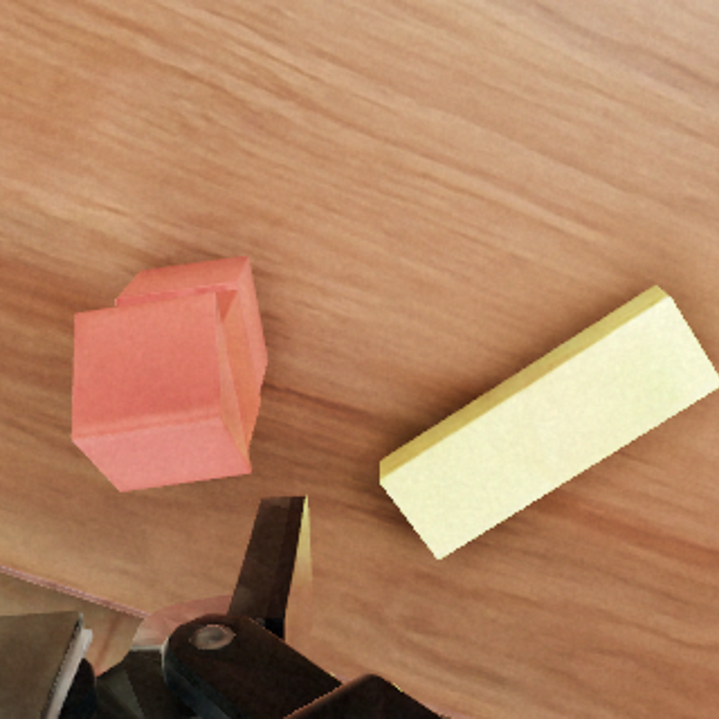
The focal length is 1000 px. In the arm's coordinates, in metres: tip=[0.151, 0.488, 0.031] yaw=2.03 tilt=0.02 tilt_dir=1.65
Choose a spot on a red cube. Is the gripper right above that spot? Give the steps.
Red cube: at (241, 340)
Spot straight below the gripper: (490, 336)
Offset right in the image ≈ -0.062 m
Offset up in the image ≈ 0.013 m
Image right, in the arm's axes = (cos(yaw), sin(yaw)) = (cos(2.03), sin(2.03)) = (-0.443, 0.896)
Image up, in the arm's axes = (-sin(yaw), cos(yaw)) = (-0.896, -0.443)
Move = offset right * image right + offset up * image up = -0.062 * (-0.443, 0.896) + 0.013 * (-0.896, -0.443) = (0.016, -0.061) m
Target = tip + move = (0.151, 0.488) + (0.016, -0.061) = (0.167, 0.427) m
Length of the move = sqrt(0.016^2 + (-0.061)^2) = 0.063 m
Lined up (within 0.02 m)? 0.063 >= 0.02, so no
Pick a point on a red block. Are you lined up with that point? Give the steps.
Red block: at (158, 376)
Spot straight below the gripper: (490, 336)
Offset right in the image ≈ -0.073 m
Offset up in the image ≈ 0.016 m (as if seen from straight overhead; perspective puts the point's pixel below the landing spot)
Image right, in the arm's axes = (cos(yaw), sin(yaw)) = (cos(2.03), sin(2.03)) = (-0.443, 0.896)
Image up, in the arm's axes = (-sin(yaw), cos(yaw)) = (-0.896, -0.443)
Move = offset right * image right + offset up * image up = -0.073 * (-0.443, 0.896) + 0.016 * (-0.896, -0.443) = (0.018, -0.072) m
Target = tip + move = (0.151, 0.488) + (0.018, -0.072) = (0.169, 0.416) m
Length of the move = sqrt(0.018^2 + (-0.072)^2) = 0.074 m
Lined up (within 0.02 m)? 0.074 >= 0.02, so no
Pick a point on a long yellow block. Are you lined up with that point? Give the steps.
Long yellow block: at (612, 405)
Spot straight below the gripper: (490, 336)
Offset right in the image ≈ 0.030 m
Offset up in the image ≈ -0.016 m
Image right, in the arm's axes = (cos(yaw), sin(yaw)) = (cos(2.03), sin(2.03)) = (-0.443, 0.896)
Image up, in the arm's axes = (-sin(yaw), cos(yaw)) = (-0.896, -0.443)
Move = offset right * image right + offset up * image up = 0.030 * (-0.443, 0.896) + (-0.016) * (-0.896, -0.443) = (0.001, 0.034) m
Target = tip + move = (0.151, 0.488) + (0.001, 0.034) = (0.152, 0.522) m
Length of the move = sqrt(0.001^2 + 0.034^2) = 0.034 m
Lined up (within 0.02 m)? 0.034 >= 0.02, so no
